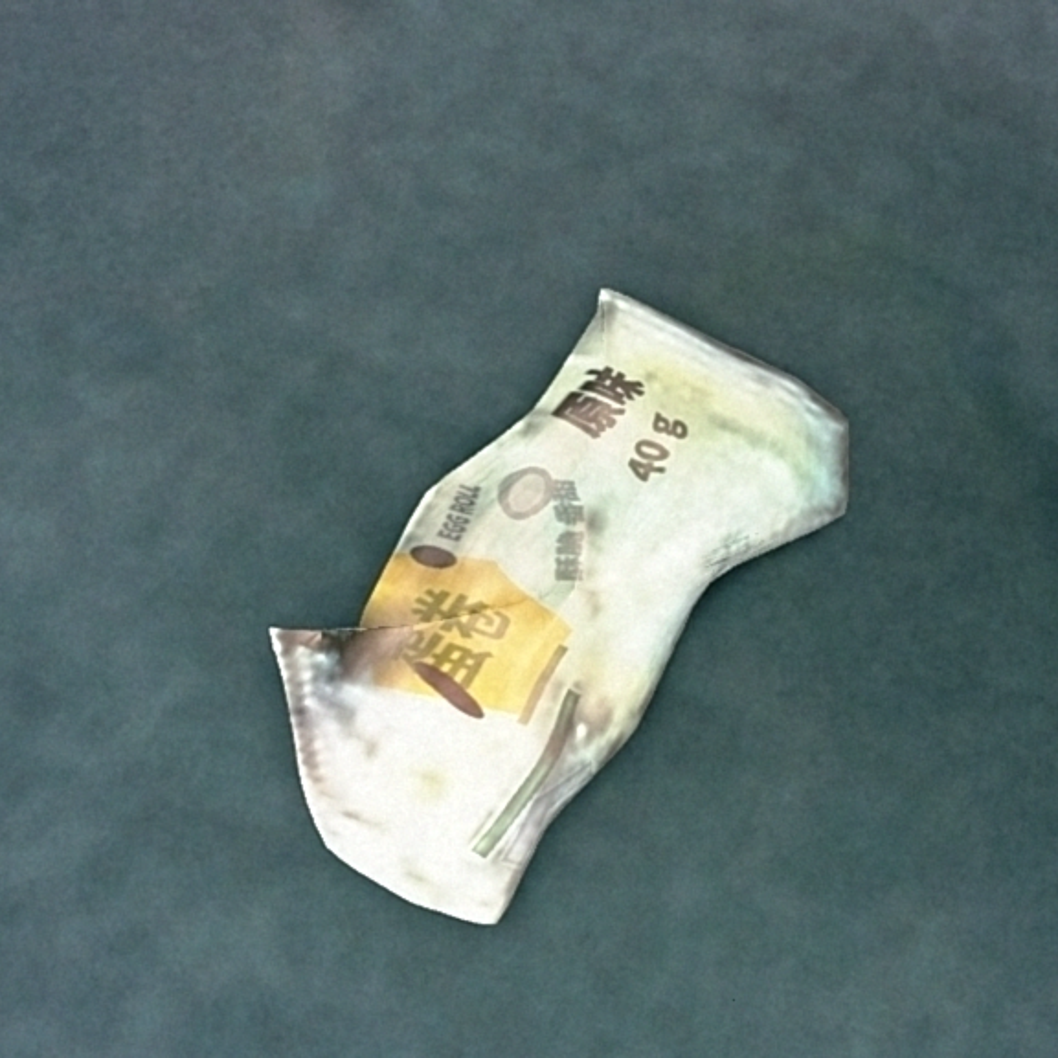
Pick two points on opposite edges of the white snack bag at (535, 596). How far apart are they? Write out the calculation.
Physical span ≈ 20.1 cm
Opposite edges: (325, 844), (743, 352)
Apparent span = √((743 - 325)² + (844 - 352)²) = 646 px
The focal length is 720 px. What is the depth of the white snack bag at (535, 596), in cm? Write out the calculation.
Distance from the camera = focal length × physical span / apparent span = 720 × 20.1 / 646 = 22.4 cm
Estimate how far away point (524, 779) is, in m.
0.202
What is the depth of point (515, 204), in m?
0.264
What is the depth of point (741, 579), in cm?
23.5
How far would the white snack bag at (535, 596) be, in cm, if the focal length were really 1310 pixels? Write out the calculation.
Distance from the camera = focal length × physical span / apparent span = 1310 × 20.1 / 646 = 40.8 cm
